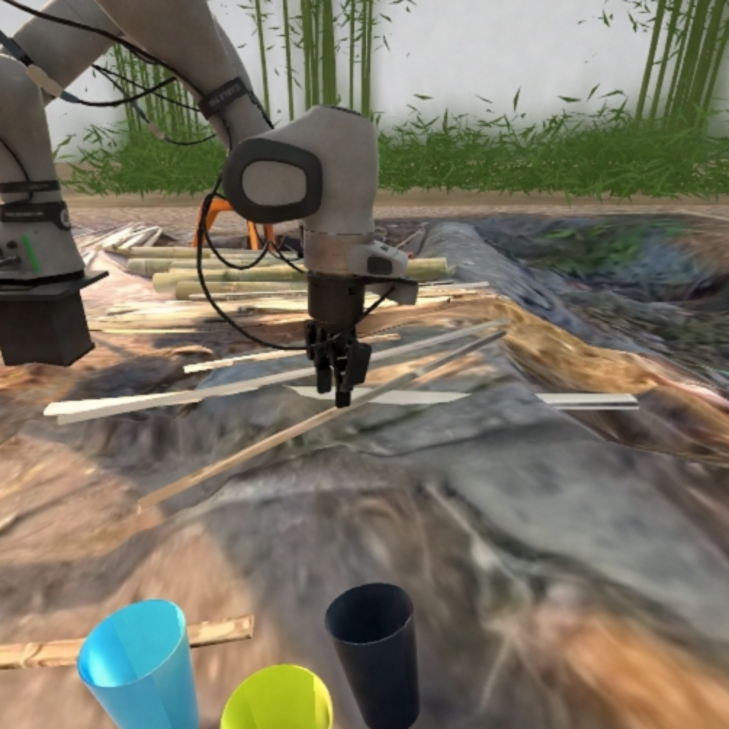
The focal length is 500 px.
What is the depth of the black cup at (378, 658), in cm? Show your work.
Real span: about 5.9 cm
Edge pixels: (340, 661), (416, 656)
Span in pixels = sqrt((416 - 340)^2 + (661 - 656)^2) = 76 px
Distance = focal length * real span / span in pixels = 500 * 5.9 / 76 = 38.8 cm
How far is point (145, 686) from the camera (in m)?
0.337
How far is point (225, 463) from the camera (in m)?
0.656
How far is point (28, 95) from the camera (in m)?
0.877
